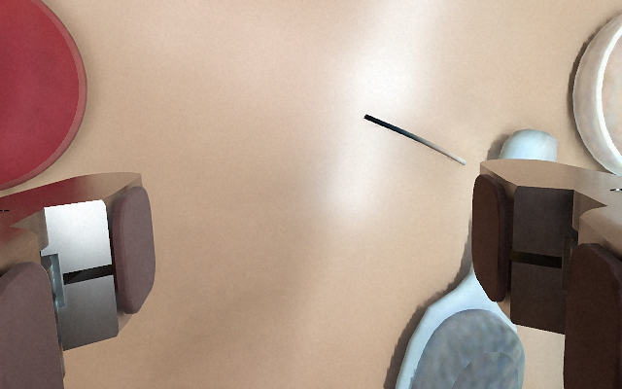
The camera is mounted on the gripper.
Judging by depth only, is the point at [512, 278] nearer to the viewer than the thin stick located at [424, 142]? yes
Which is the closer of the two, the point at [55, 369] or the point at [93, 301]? the point at [55, 369]
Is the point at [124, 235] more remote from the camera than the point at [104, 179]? no
